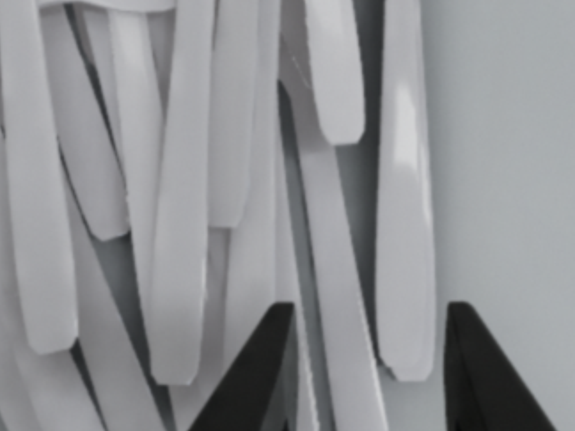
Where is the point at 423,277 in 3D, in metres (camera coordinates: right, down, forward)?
(0.027, 0.012, 0.159)

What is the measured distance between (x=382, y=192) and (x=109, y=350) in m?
0.063

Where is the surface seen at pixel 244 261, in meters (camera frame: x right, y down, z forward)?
(-0.008, 0.009, 0.160)

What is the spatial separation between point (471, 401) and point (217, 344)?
0.272 ft

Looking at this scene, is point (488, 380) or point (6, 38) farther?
point (6, 38)

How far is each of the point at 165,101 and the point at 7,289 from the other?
48 mm

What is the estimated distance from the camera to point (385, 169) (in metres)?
0.158

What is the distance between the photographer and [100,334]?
0.558ft

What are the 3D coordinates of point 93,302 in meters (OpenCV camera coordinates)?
(-0.039, 0.017, 0.171)

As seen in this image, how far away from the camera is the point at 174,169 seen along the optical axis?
0.159 metres

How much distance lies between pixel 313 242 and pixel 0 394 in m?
0.068

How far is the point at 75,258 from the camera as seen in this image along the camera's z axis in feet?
0.564

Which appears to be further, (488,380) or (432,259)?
(432,259)

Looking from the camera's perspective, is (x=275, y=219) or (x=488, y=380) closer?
(x=488, y=380)

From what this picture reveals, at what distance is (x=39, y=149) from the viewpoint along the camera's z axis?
157 mm

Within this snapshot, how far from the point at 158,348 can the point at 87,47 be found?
0.220 ft

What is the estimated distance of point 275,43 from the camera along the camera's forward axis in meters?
0.159

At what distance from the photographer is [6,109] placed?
0.159 meters

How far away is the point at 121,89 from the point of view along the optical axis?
0.165m

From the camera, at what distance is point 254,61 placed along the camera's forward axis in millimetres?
158
